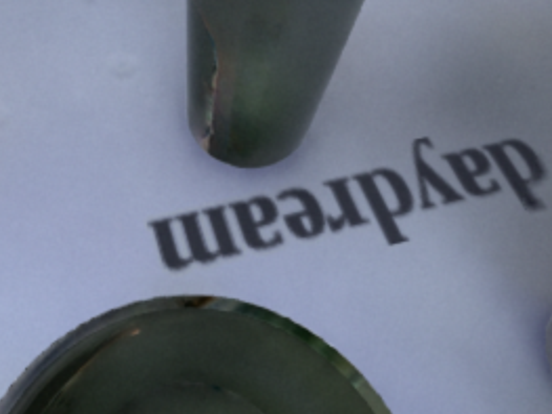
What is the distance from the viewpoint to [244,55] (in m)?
0.18

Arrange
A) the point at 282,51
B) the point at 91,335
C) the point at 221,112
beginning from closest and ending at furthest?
1. the point at 91,335
2. the point at 282,51
3. the point at 221,112

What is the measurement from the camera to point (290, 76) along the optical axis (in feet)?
0.64

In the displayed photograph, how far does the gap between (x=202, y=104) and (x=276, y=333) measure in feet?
0.49

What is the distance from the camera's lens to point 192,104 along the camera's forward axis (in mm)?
229

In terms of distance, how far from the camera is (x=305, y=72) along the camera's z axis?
0.20 m

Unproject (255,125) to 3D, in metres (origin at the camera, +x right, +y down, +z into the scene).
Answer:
(-0.010, -0.035, 0.217)

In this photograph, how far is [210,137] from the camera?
0.763ft

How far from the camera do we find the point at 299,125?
0.23m

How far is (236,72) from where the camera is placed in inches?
7.58

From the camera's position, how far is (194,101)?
8.85 inches

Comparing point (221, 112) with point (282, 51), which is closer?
point (282, 51)

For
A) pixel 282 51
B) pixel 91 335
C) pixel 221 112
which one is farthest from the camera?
pixel 221 112

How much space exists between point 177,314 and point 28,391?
1.18 inches

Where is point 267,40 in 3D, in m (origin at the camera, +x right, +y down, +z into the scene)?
(-0.004, -0.057, 0.178)

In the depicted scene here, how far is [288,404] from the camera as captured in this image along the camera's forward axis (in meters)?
0.12

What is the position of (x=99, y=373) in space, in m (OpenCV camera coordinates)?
(-0.039, 0.037, 0.102)

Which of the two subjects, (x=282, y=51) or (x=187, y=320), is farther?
(x=282, y=51)

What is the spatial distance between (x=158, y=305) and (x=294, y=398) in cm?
4.8

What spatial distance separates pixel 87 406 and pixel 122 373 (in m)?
0.01

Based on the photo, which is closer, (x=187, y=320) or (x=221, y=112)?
(x=187, y=320)

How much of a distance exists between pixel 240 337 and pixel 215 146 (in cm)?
14.9
